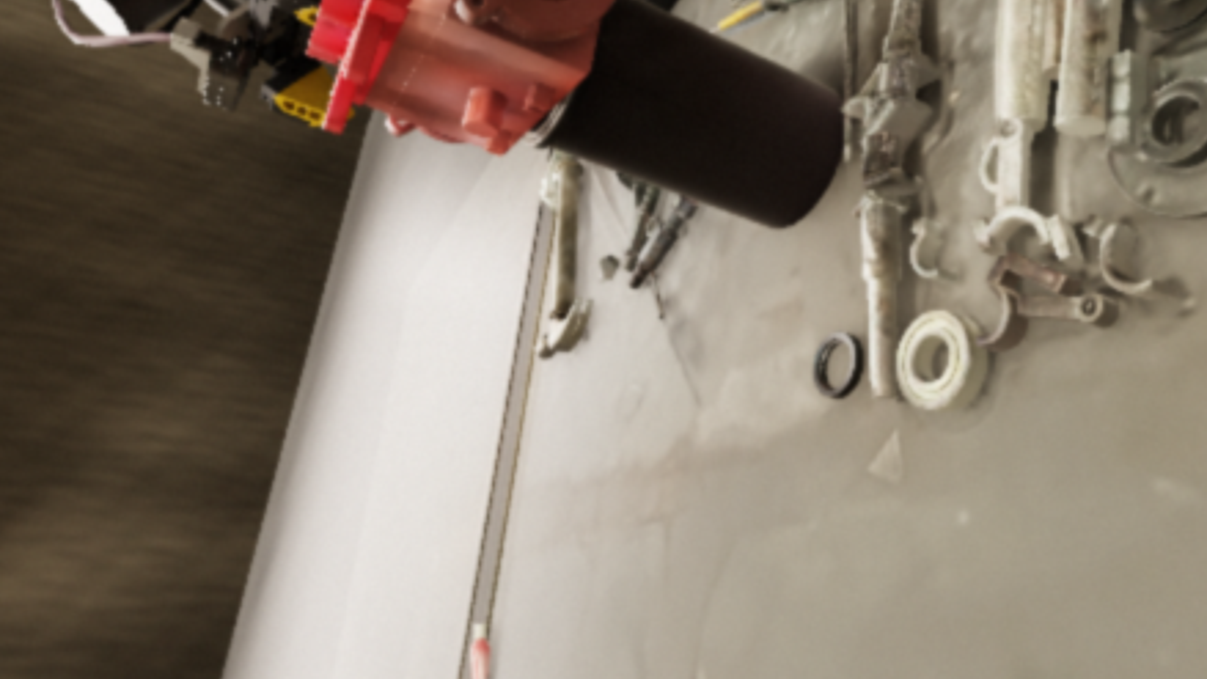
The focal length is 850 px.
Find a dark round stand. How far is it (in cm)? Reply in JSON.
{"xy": [751, 160], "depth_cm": 58.5}
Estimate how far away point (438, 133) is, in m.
0.616
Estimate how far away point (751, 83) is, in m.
0.578
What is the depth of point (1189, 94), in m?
0.364
